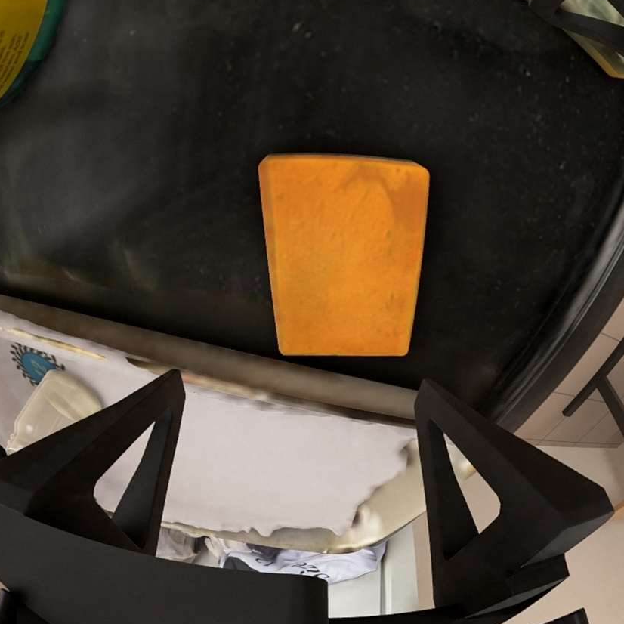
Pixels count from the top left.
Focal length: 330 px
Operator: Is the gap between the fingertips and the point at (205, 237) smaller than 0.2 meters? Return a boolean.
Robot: True
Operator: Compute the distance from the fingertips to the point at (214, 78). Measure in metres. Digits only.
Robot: 0.138
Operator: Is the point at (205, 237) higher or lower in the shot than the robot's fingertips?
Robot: Higher
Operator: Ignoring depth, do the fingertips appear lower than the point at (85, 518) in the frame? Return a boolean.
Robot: False
